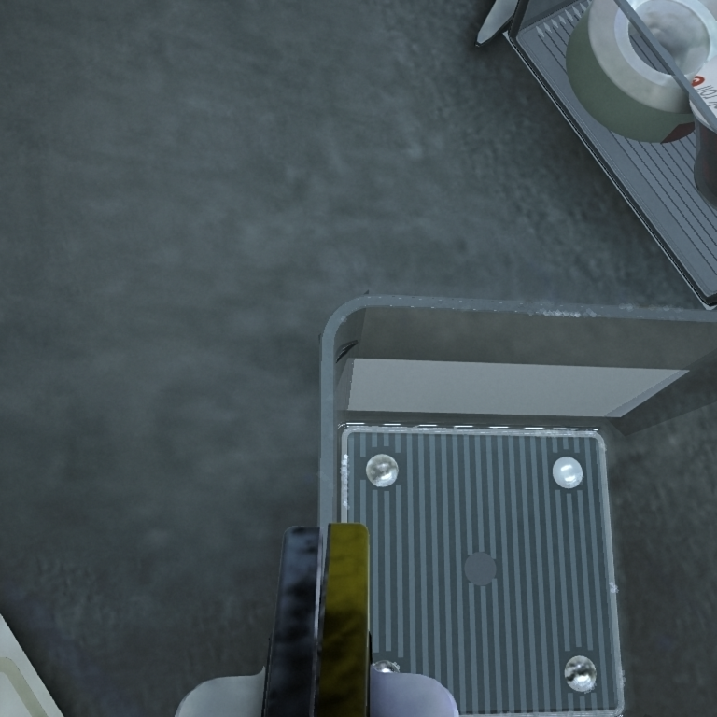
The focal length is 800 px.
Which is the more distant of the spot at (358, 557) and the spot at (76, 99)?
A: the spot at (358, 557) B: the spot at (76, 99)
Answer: B
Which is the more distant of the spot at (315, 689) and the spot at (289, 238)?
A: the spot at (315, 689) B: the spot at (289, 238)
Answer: B
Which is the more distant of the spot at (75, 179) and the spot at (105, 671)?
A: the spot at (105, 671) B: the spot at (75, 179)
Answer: B
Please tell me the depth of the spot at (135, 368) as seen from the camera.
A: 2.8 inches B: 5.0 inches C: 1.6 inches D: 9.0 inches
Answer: D
